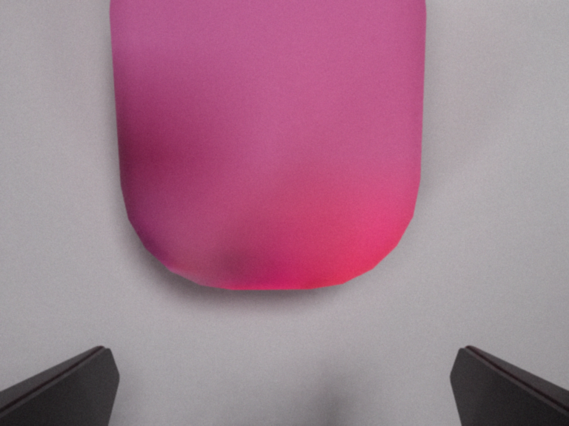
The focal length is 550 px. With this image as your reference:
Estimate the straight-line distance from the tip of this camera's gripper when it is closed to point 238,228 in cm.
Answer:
3.4

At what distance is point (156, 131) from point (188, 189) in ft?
0.051

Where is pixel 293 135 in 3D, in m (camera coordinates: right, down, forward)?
(0.002, -0.018, 0.129)

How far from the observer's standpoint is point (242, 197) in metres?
0.132

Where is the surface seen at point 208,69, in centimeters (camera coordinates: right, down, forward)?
(-1.7, -3.3, 12.6)

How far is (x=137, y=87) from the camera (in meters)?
0.128

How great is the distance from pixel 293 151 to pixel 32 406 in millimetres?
76

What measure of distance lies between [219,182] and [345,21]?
47mm

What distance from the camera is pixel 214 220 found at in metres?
0.133

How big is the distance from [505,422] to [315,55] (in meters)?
0.084

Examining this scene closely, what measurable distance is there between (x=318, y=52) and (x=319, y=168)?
0.087ft

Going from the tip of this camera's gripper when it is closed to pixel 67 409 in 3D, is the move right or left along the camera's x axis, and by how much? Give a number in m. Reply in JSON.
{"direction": "left", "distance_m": 0.036}

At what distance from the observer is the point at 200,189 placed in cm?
13.1

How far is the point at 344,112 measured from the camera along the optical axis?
12.8 centimetres

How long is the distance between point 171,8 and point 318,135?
4.4 cm

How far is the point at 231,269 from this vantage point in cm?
13.7

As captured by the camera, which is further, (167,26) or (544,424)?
(167,26)

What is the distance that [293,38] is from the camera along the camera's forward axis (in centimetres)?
12.5

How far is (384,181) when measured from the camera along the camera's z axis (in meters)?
0.132

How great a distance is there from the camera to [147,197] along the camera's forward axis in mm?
133

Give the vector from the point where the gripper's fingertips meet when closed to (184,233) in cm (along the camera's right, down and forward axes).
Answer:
(-2.4, -2.6, 1.7)

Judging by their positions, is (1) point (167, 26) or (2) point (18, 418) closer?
(2) point (18, 418)

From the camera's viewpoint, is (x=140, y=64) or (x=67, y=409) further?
(x=140, y=64)

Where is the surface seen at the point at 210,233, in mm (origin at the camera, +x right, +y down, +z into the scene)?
(-18, 5, 133)

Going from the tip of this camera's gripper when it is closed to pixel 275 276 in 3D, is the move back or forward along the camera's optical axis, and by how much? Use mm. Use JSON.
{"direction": "forward", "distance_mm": 22}
